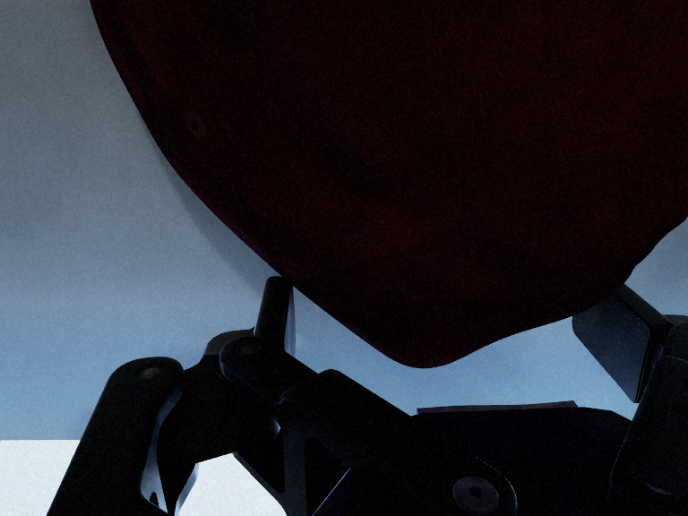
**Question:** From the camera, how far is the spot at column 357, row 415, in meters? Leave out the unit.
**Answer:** 0.086

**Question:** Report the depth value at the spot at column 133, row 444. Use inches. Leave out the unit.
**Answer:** 3.4

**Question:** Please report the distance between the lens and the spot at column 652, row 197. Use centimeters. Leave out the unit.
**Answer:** 9.2

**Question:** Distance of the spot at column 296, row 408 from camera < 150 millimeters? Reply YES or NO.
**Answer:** YES

